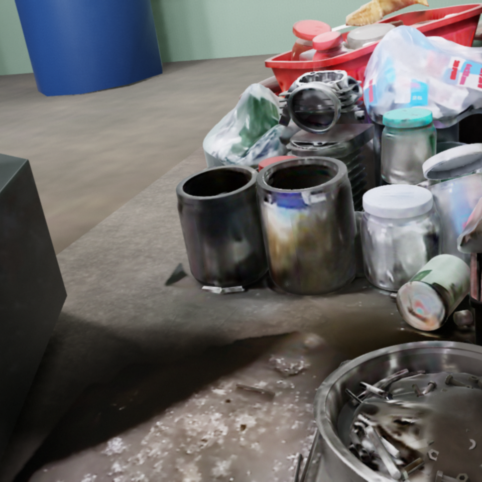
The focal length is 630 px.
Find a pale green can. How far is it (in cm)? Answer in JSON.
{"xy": [431, 293], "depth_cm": 75.4}
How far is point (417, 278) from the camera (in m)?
0.770
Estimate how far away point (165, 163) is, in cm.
157.9
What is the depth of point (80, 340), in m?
0.883
